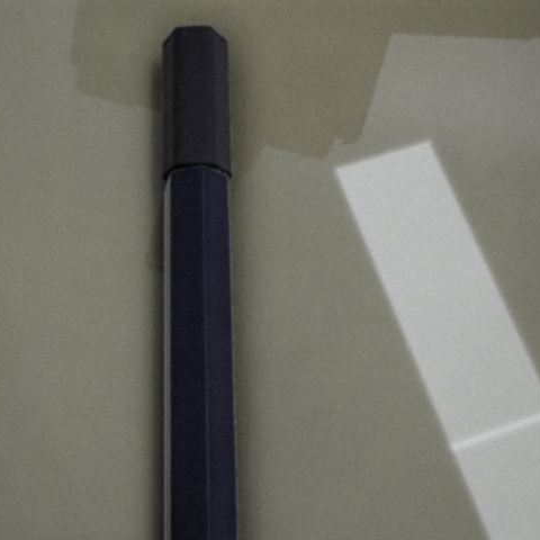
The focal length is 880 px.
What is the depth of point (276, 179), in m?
0.151
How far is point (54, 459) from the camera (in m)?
0.134
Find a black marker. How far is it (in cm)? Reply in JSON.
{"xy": [206, 511], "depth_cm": 12.1}
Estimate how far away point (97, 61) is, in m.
0.158
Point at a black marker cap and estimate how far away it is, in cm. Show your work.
Position in the image: (204, 116)
Endpoints: (162, 104), (230, 102)
Apparent size = √((230 − 162)² + (104 − 102)²) = 68 px
True size ≈ 1.1 cm
Distance from the camera = focal length × true size ÷ apparent size = 880 × 1.1 ÷ 68 = 14.2 cm
